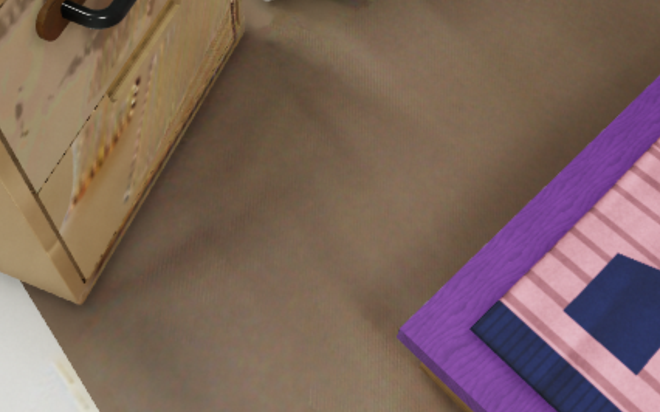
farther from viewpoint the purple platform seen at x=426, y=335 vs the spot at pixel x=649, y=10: the spot at pixel x=649, y=10
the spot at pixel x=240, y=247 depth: 703 mm
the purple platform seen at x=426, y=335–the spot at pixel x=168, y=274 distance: 244 mm
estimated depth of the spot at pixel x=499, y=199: 740 mm
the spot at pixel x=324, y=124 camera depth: 769 mm
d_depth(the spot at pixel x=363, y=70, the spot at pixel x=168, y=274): 117 mm
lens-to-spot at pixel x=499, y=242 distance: 610 mm
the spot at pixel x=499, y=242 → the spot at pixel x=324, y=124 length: 236 mm
